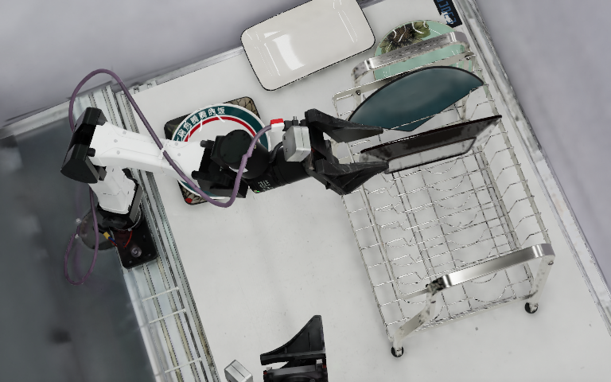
Operator: how far away is the silver metal dish rack at (402, 333) from the camera in this shot
Answer in meters.
Robot: 1.88 m
Operator: depth from camera for the white rectangular plate at (317, 37)
Answer in meters.
Robot: 2.26 m
Operator: If you measured straight from the white rectangular plate at (317, 37) to the square plate at (251, 106) with a ruler, what would you get? Answer in meters.
Robot: 0.21 m
Operator: What's the camera depth reading for the square plate at (251, 106)? Answer in meters.
Robot: 2.20 m
Operator: Find the distance between the spot at pixel (352, 272) and the camera. Answer in meters.
Robot: 2.09 m
Operator: distance camera the spot at pixel (73, 56)
Answer in meters.
Robot: 2.13 m
Operator: i need the depth for the spot at pixel (348, 33)
Answer in meters.
Robot: 2.25 m
Operator: Along the viewing direction, how far away is the spot at pixel (143, 366)? Answer in meters.
Robot: 2.07 m
